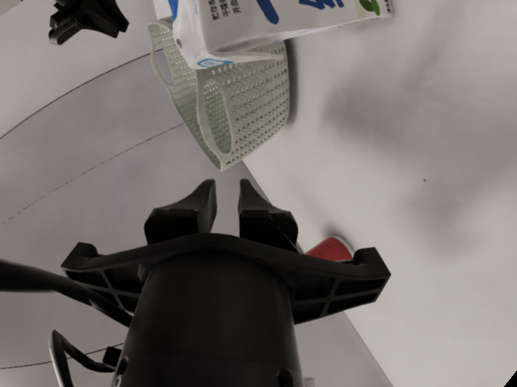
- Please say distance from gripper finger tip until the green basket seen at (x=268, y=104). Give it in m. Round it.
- That's about 0.09 metres.
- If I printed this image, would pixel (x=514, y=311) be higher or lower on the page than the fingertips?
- In the image, pixel (x=514, y=311) appears lower than the fingertips.
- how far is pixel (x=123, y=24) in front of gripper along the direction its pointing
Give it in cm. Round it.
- Around 20 centimetres forward.
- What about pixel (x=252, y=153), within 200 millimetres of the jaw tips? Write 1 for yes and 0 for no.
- 0
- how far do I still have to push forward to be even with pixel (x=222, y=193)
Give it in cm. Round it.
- I'd say 26 centimetres.
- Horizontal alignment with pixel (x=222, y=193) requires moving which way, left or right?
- Looks like left.
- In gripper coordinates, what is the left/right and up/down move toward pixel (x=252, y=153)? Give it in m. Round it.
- You'd move 0.03 metres right and 0.06 metres down.
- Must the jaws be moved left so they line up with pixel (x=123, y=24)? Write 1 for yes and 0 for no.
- 1
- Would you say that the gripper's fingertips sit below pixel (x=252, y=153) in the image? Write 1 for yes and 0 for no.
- 1.
